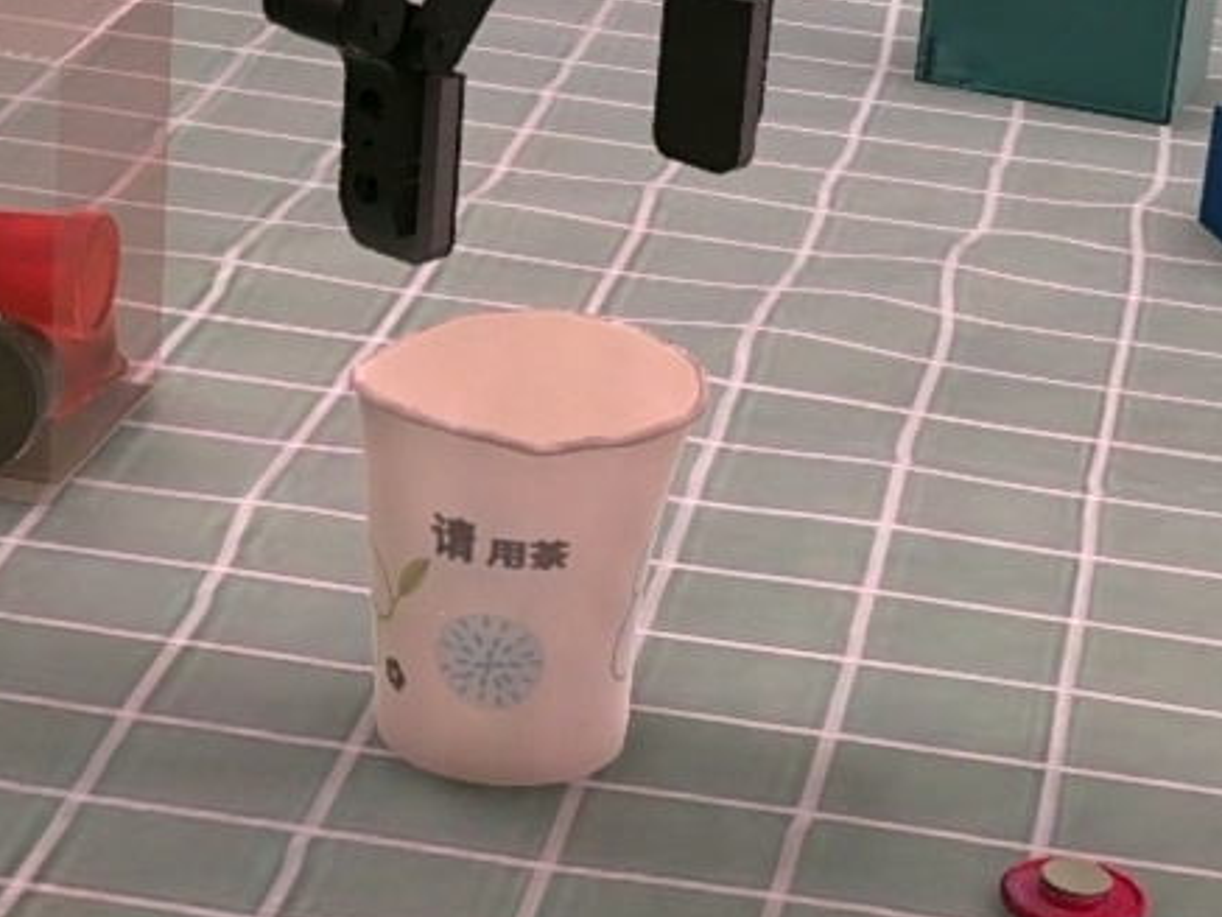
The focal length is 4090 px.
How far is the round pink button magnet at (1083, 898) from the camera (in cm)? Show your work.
True size ≈ 2.9 cm
Opposite edges: (1001, 898), (1146, 898)
Size in the image = 1146 − 1001 = 145 px
Depth = focal length × true size / size in the image = 4090 × 2.9 / 145 = 81.8 cm
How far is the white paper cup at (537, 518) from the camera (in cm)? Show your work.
True size ≈ 10.1 cm
Opposite edges: (525, 308), (554, 782)
Size in the image = √((554 − 525)² + (782 − 308)²) = 475 px
Depth = focal length × true size / size in the image = 4090 × 10.1 / 475 = 87.0 cm
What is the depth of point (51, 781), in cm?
81.8
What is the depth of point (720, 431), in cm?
102.6
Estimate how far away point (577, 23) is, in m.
1.35
